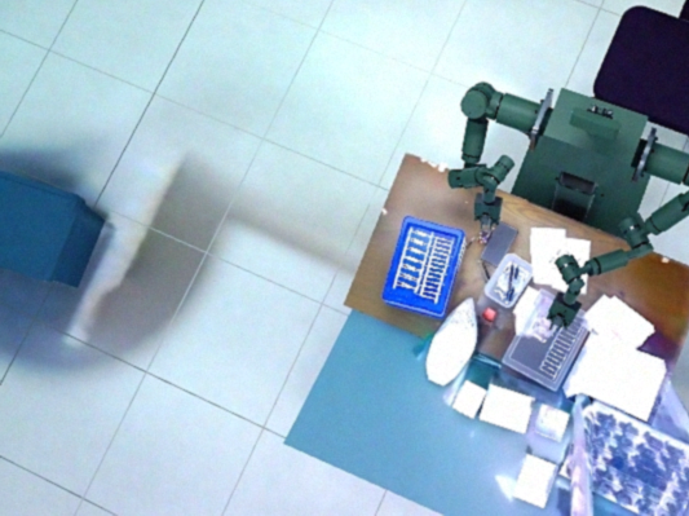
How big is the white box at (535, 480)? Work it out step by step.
Actual size ~ 15.1 cm
Edge pixels: (528, 501), (542, 460)
Size in the image = sqrt((542 - 528)**2 + (501 - 460)**2) = 43 px
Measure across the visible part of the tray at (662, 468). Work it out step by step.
Actual size ~ 30.0 cm
Edge pixels: (615, 502), (652, 426)
Size in the image = sqrt((652 - 615)**2 + (502 - 426)**2) = 85 px
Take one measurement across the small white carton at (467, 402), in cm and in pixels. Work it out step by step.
Actual size ~ 11.3 cm
Edge pixels: (462, 413), (476, 385)
Size in the image = sqrt((476 - 462)**2 + (413 - 385)**2) = 31 px
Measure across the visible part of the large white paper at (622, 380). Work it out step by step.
Actual size ~ 31.4 cm
Edge pixels: (573, 364), (657, 392)
Size in the image = sqrt((657 - 573)**2 + (392 - 364)**2) = 89 px
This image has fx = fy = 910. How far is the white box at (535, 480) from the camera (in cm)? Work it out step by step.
Distance = focal length * actual size / size in the image = 910 * 15.1 / 43 = 319.6 cm
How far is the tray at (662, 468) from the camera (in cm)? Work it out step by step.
Distance = focal length * actual size / size in the image = 910 * 30.0 / 85 = 321.2 cm
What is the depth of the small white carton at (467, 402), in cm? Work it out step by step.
Distance = focal length * actual size / size in the image = 910 * 11.3 / 31 = 331.7 cm
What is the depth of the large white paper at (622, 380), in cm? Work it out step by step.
Distance = focal length * actual size / size in the image = 910 * 31.4 / 89 = 321.1 cm
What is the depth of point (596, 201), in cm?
395.8
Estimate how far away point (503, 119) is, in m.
3.076
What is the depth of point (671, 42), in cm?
390.7
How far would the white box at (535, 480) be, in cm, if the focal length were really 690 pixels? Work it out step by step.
Distance = focal length * actual size / size in the image = 690 * 15.1 / 43 = 242.3 cm
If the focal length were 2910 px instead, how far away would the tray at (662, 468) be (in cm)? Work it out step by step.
Distance = focal length * actual size / size in the image = 2910 * 30.0 / 85 = 1027.1 cm
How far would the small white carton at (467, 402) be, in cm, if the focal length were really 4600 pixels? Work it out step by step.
Distance = focal length * actual size / size in the image = 4600 * 11.3 / 31 = 1676.8 cm
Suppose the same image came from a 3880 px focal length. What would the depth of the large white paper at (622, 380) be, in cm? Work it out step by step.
Distance = focal length * actual size / size in the image = 3880 * 31.4 / 89 = 1368.9 cm
